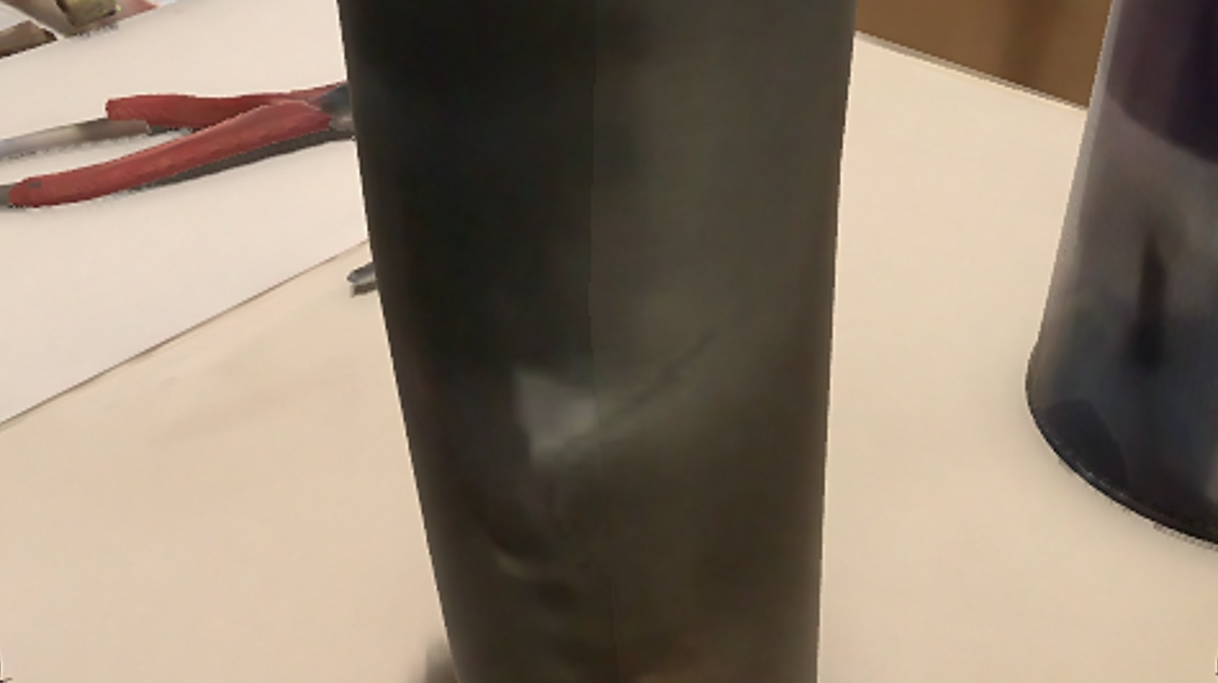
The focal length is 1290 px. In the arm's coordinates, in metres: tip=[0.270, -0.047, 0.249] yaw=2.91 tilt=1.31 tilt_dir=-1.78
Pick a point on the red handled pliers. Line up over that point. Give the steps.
Red handled pliers: at (242, 116)
Where the gripper would land: below the image
Offset right in the image ≈ -0.124 m
Offset up in the image ≈ 0.384 m
Image right, in the arm's axes = (cos(yaw), sin(yaw)) = (cos(2.91), sin(2.91)) = (-0.973, 0.230)
Image up, in the arm's axes = (-sin(yaw), cos(yaw)) = (-0.230, -0.973)
Move = offset right · image right + offset up · image up = -0.124 · (-0.973, 0.230) + 0.384 · (-0.230, -0.973) = (0.032, -0.402) m
New position = tip + move = (0.270, -0.047) + (0.032, -0.402) = (0.302, -0.449) m
Distance to move = √(0.032² + (-0.402)²) = 0.403 m
Lined up already (within 0.02 m)? 0.403 ≥ 0.02, so no
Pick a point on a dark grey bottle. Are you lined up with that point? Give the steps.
Dark grey bottle: at (641, 355)
Where the gripper would land: below the image
Offset right in the image ≈ 0.007 m
Offset up in the image ≈ 0.080 m
Image right, in the arm's axes = (cos(yaw), sin(yaw)) = (cos(2.91), sin(2.91)) = (-0.973, 0.230)
Image up, in the arm's axes = (-sin(yaw), cos(yaw)) = (-0.230, -0.973)
Move = offset right · image right + offset up · image up = 0.007 · (-0.973, 0.230) + 0.080 · (-0.230, -0.973) = (-0.025, -0.076) m
New position = tip + move = (0.270, -0.047) + (-0.025, -0.076) = (0.245, -0.123) m
Distance to move = √((-0.025)² + (-0.076)²) = 0.080 m
Lined up (within 0.02 m)? 0.080 ≥ 0.02, so no
